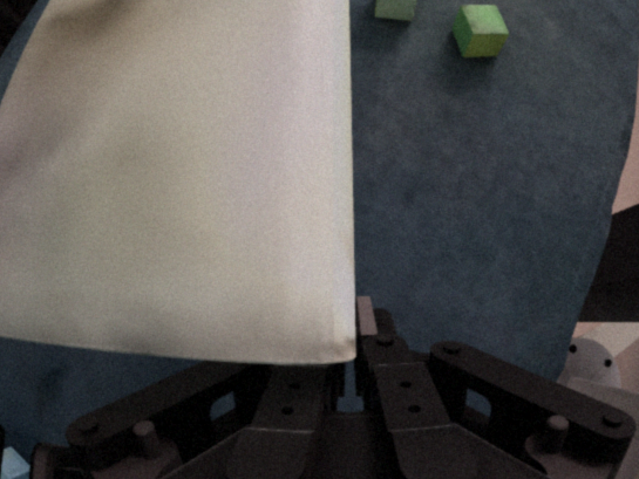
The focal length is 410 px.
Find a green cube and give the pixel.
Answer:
(477, 40)

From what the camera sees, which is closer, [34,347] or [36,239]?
[36,239]

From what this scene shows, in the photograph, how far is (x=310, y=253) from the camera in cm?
7.7

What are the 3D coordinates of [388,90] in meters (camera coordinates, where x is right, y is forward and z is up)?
(0.056, 0.324, 0.125)

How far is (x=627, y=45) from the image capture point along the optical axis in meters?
0.325

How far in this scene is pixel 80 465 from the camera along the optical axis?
68 millimetres

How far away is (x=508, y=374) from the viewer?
0.089 m

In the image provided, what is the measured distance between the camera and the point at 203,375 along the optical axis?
9.6 cm

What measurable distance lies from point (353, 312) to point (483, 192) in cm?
25.5

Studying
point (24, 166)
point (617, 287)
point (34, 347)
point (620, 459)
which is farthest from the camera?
point (617, 287)

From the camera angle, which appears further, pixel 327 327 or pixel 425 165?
pixel 425 165

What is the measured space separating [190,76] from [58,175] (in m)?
0.039

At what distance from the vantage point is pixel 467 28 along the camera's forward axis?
0.983ft

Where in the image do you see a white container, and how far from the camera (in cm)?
(198,130), 8.3 cm

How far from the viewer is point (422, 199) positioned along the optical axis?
12.00 inches

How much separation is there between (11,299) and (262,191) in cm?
6.5

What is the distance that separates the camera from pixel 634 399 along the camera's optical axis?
0.415 metres

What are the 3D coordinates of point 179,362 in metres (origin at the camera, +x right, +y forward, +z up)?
(-0.109, 0.294, -0.093)

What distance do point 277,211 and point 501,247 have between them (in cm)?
26.3
